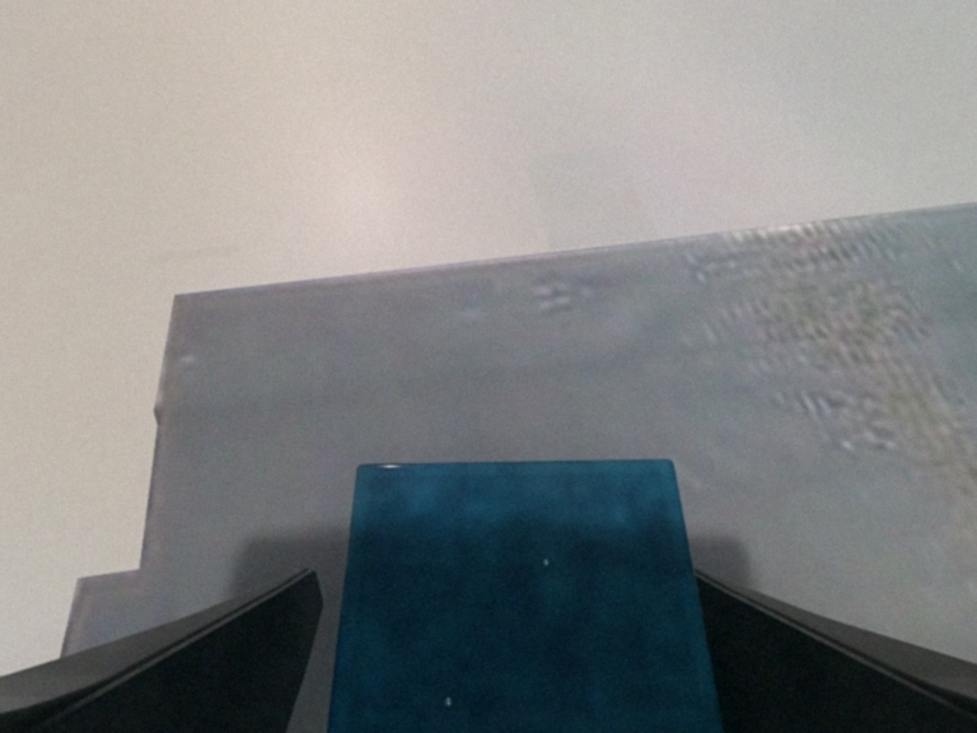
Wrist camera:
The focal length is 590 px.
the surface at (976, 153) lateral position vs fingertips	0.193 metres to the right.
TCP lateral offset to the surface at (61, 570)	0.116 metres to the left.
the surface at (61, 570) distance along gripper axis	0.024 metres.
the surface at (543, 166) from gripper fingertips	0.171 metres.
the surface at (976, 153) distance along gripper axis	0.168 metres.
